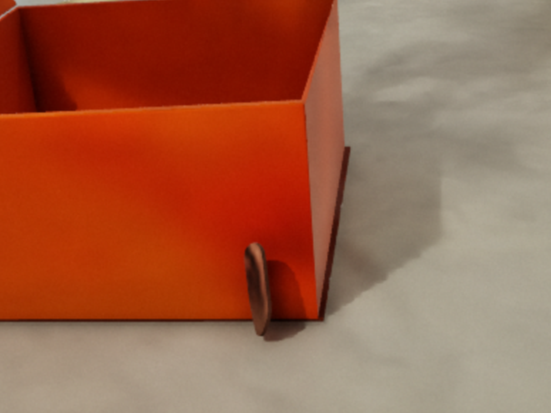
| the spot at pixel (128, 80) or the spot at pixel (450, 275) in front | The spot at pixel (450, 275). |
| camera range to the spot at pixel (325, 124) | 51.2 cm. |
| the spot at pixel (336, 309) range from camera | 46.5 cm. |
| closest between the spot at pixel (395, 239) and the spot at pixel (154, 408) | The spot at pixel (154, 408). |
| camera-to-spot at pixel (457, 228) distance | 53.1 cm. |
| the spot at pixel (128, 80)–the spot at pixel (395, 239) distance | 20.9 cm. |
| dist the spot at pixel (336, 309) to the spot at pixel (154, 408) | 10.1 cm. |
